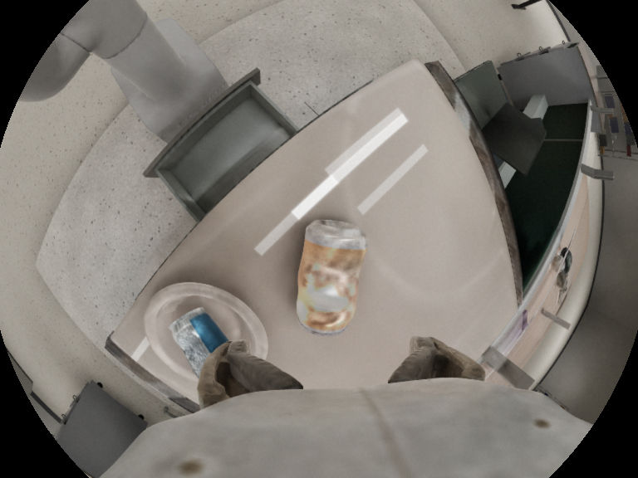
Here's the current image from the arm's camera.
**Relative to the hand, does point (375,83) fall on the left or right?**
right

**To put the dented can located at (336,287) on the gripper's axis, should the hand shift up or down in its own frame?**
up

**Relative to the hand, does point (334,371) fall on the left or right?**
right

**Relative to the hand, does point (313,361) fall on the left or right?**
left

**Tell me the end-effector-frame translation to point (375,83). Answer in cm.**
6.0 centimetres to the right; 26.6 centimetres up; 5.3 centimetres forward

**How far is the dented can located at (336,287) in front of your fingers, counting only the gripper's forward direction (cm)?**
~6.0 centimetres

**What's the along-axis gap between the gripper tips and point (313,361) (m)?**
~0.160 metres

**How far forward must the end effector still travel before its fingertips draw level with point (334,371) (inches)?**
~6.9 inches

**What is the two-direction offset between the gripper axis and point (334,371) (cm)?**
1.6 centimetres to the right; 10.9 centimetres down

